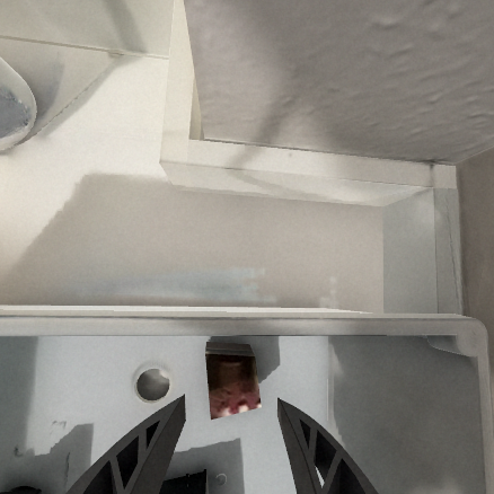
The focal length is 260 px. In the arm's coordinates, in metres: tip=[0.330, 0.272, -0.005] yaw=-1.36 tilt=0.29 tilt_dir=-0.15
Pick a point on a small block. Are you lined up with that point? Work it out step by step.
Small block: at (222, 364)
Going straight down, the gripper lands at: (231, 391)
Error right in the picture ≈ -0.005 m
Error up in the picture ≈ 0.015 m
Picture right, in the arm's axes = (cos(yaw), sin(yaw)) = (cos(-1.36), sin(-1.36)) = (0.209, -0.978)
Picture up, in the arm's axes = (-sin(yaw), cos(yaw)) = (0.978, 0.209)
Move = error right × picture right + error up × picture up = -0.005 × (0.209, -0.978) + 0.015 × (0.978, 0.209) = (0.014, 0.008) m
New position = tip + move = (0.330, 0.272) + (0.014, 0.008) = (0.344, 0.280) m
Length of the move = √(0.014² + 0.008²) = 0.016 m
Lined up (within 0.02 m)? 0.016 < 0.02, so yes
